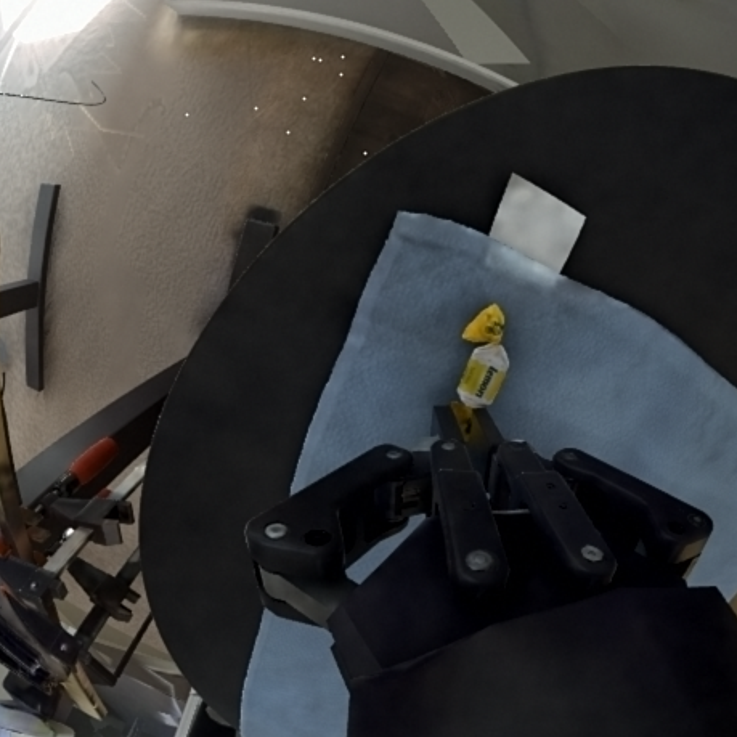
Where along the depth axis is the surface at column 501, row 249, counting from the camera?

The camera is 15.9 cm from the surface at column 501, row 249.

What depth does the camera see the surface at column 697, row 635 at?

I'd say 2.7 cm.

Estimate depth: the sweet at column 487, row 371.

15.1 cm from the camera.

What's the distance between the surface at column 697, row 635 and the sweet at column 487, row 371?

Around 12.7 cm.

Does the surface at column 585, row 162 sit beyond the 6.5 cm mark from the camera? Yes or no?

yes

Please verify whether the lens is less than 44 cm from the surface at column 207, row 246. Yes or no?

no

